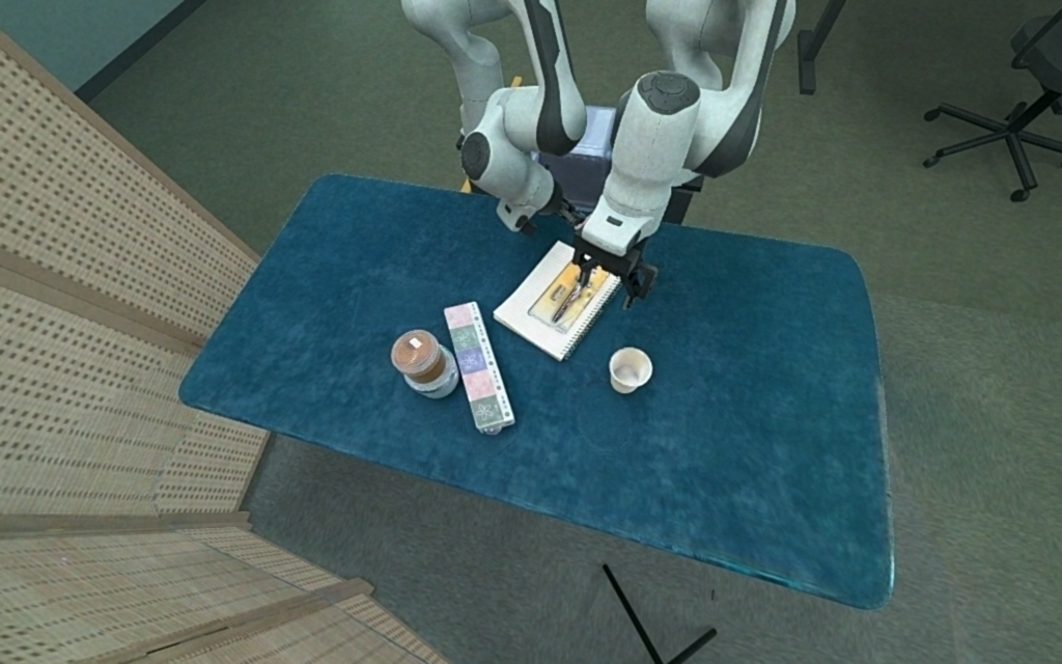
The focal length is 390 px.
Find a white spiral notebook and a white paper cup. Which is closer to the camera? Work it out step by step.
White spiral notebook: at (523, 299), depth ≈ 85.1 cm
White paper cup: at (632, 369), depth ≈ 75.6 cm
Comparison: 75.6 < 85.1
Closer to the camera: white paper cup
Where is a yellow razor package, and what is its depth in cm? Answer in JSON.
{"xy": [558, 307], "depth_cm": 82.6}
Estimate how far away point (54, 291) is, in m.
0.833
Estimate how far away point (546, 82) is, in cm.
55.7
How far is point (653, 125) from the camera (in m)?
0.419
